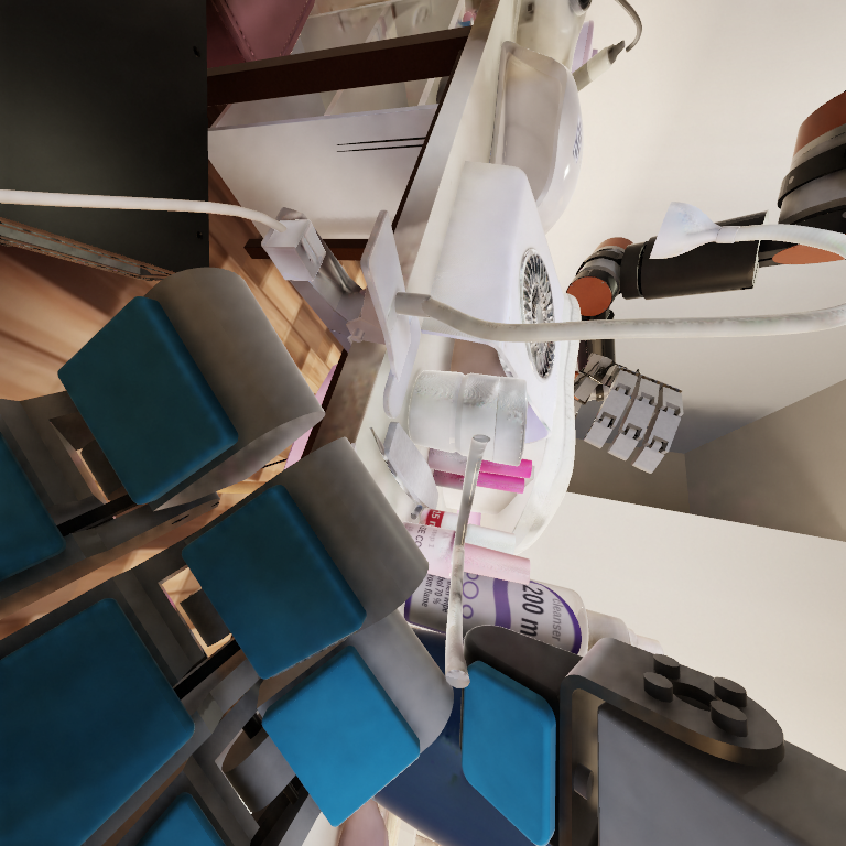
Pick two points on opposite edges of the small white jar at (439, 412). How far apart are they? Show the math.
True size ≈ 5.1 cm
Edges: (408, 410), (495, 418)
Size in pixels = sqrt((495 - 408)^2 + (418 - 410)^2) = 87 px
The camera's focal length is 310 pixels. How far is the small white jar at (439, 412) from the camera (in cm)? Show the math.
Distance = focal length * true size / size in pixels = 310 * 5.1 / 87 = 18.2 cm
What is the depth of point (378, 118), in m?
0.65
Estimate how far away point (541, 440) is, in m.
0.32
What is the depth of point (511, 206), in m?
0.23
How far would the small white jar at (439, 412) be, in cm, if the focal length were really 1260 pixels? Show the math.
Distance = focal length * true size / size in pixels = 1260 * 5.1 / 87 = 73.9 cm
